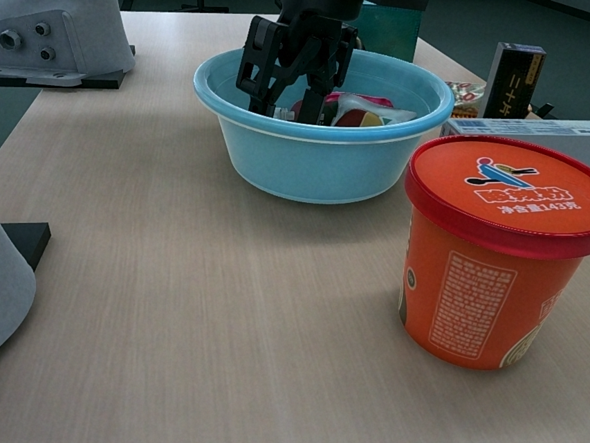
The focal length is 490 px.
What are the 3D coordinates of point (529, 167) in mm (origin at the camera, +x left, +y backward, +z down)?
(-140, -292, -32)

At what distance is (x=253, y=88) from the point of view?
1.300 feet

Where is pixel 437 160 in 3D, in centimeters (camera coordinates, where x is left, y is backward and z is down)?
(-8.5, -29.3, -3.6)

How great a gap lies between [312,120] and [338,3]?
13.4cm

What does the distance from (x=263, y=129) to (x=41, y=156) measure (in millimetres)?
253

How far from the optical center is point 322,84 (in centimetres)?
48.1

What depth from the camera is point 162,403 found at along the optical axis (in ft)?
0.870

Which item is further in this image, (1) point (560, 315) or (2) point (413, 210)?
(1) point (560, 315)

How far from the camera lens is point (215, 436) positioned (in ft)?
0.825

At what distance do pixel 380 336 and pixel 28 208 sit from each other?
0.995ft

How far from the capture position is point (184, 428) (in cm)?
25.4

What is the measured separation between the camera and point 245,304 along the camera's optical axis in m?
0.332

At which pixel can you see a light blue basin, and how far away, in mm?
[279,161], 408 mm

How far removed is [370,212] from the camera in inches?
17.33

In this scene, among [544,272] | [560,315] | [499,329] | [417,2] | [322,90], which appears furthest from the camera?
[322,90]

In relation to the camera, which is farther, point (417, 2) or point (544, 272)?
point (417, 2)

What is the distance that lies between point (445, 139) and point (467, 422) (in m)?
0.167

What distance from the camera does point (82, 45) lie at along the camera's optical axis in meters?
0.625
